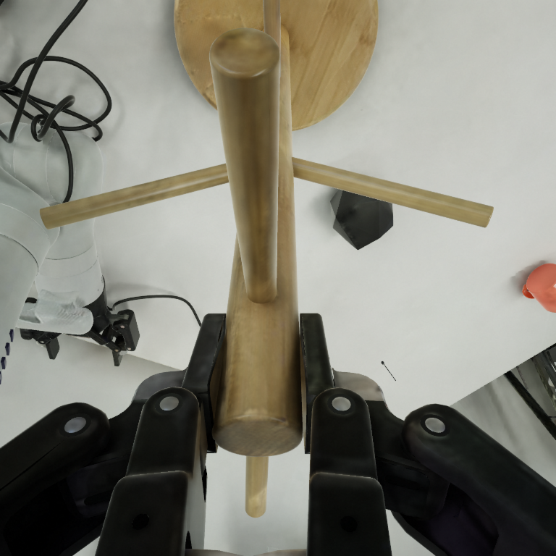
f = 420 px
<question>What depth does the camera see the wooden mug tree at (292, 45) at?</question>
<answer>34.6 cm</answer>
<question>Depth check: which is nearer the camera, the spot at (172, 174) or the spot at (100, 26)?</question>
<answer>the spot at (100, 26)</answer>
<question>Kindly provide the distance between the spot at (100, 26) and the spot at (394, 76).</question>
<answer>26.5 cm</answer>
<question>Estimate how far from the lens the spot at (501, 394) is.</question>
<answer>123.3 cm</answer>
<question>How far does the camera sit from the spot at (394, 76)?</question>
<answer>39.4 cm</answer>
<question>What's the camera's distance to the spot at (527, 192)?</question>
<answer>48.2 cm</answer>
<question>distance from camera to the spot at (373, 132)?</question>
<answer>43.2 cm</answer>
